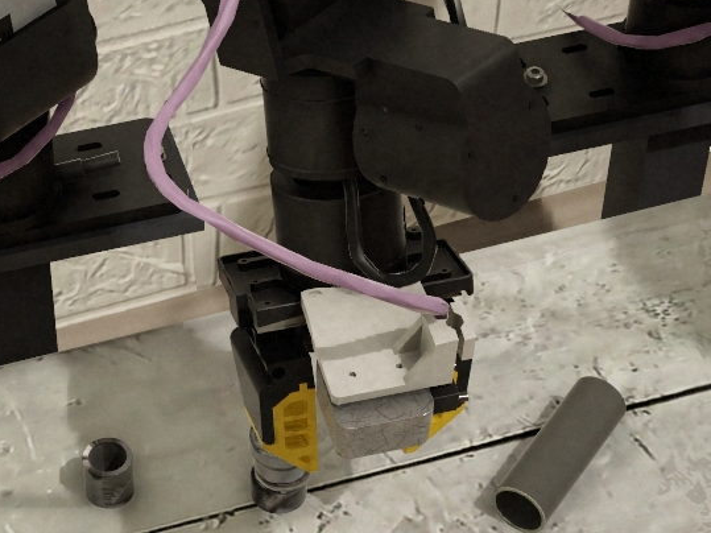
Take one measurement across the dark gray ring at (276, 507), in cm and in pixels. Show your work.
Physical size: about 2.7 cm
Opposite edges: (250, 486), (303, 502)
Size in the image = sqrt((303 - 250)^2 + (502 - 486)^2) = 55 px
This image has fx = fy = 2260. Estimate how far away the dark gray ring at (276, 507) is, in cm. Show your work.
Distance = focal length * physical size / size in the image = 2260 * 2.7 / 55 = 110.9 cm
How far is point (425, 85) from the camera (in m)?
0.89
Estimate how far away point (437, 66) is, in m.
0.89
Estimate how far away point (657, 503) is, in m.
1.11
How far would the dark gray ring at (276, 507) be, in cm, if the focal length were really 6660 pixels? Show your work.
Distance = focal length * physical size / size in the image = 6660 * 2.7 / 55 = 326.9 cm
